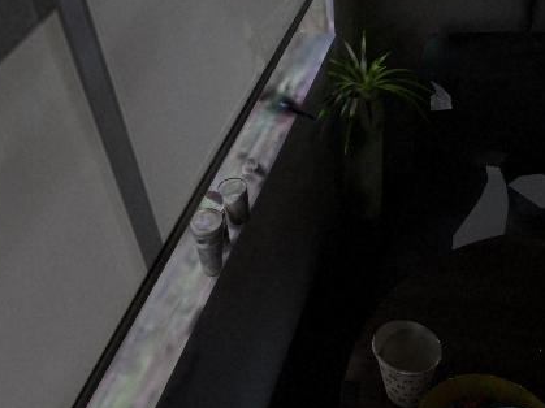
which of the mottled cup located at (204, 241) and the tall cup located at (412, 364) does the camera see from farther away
mottled cup

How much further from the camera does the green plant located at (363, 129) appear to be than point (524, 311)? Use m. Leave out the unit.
1.14

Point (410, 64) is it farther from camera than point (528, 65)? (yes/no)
Yes

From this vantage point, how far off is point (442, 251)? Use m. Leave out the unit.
2.18

